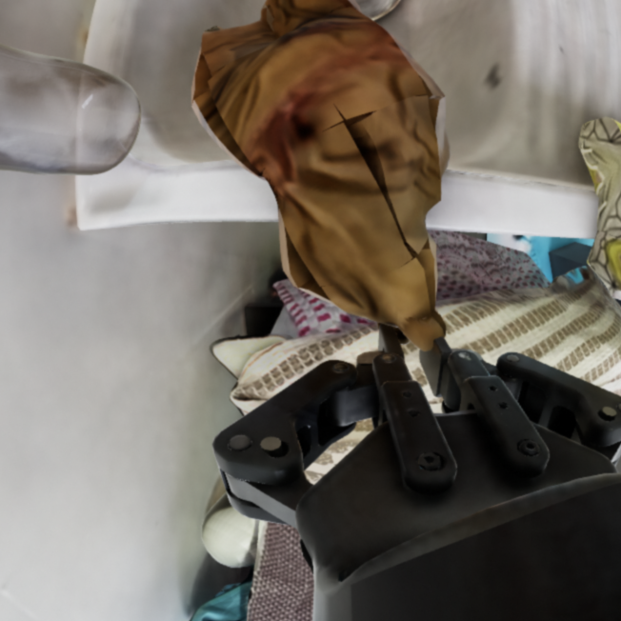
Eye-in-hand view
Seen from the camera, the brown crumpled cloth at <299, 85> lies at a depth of 96 millimetres.
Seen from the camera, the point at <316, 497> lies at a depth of 66 millimetres.
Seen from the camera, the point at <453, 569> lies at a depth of 29 millimetres.
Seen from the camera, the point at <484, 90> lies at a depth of 209 millimetres.
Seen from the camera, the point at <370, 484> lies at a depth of 69 millimetres.
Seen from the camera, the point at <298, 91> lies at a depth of 96 millimetres.
